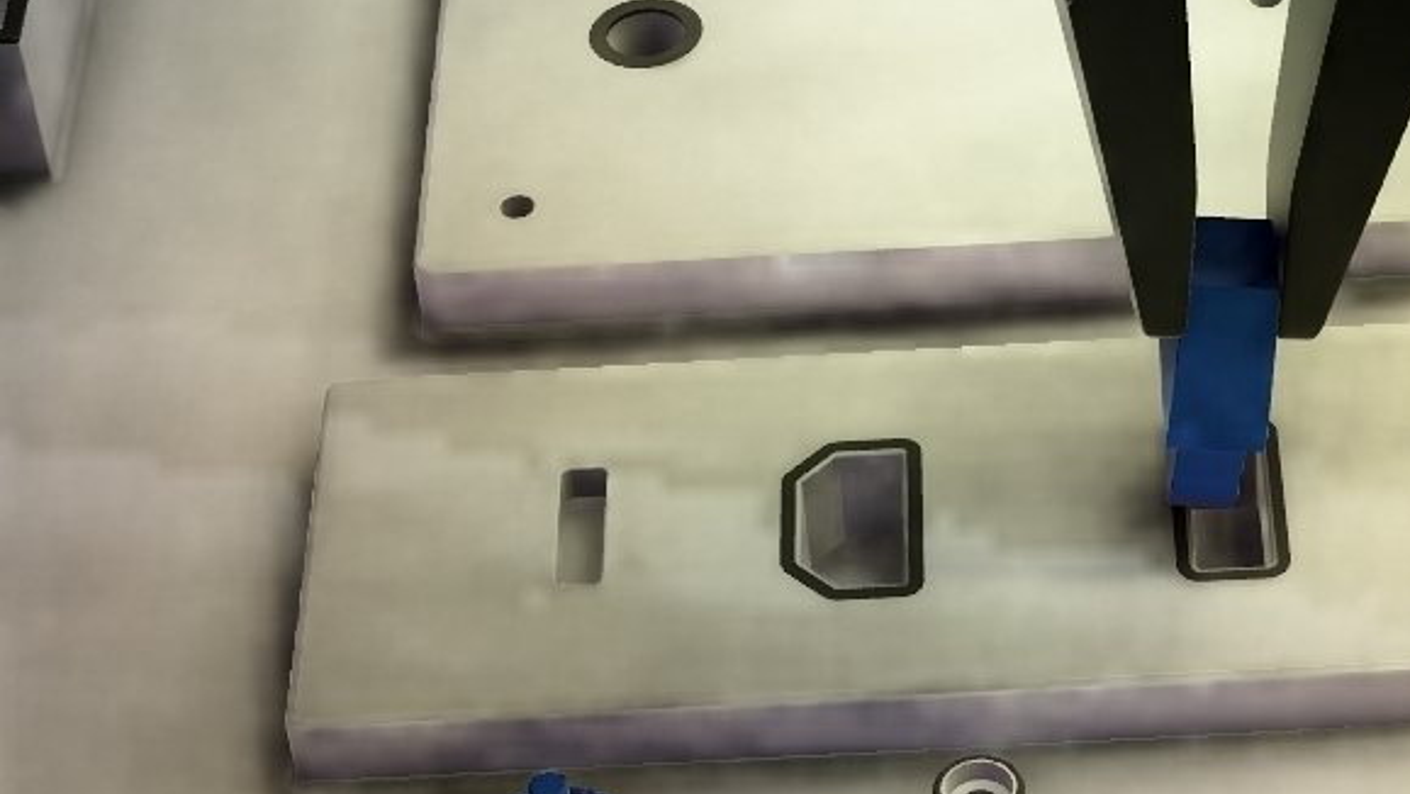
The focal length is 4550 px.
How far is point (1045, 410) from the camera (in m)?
0.461
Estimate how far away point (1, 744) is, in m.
0.447
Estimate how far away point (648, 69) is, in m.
0.506
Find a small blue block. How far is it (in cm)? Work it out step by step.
Position in the image: (1204, 376)
Edge pixels: (1208, 506), (1224, 216)
Size in the image = sqrt((1224 - 1208)**2 + (506 - 216)**2) = 290 px
Actual size ~ 2.9 cm
Distance = focal length * actual size / size in the image = 4550 * 2.9 / 290 = 45.5 cm
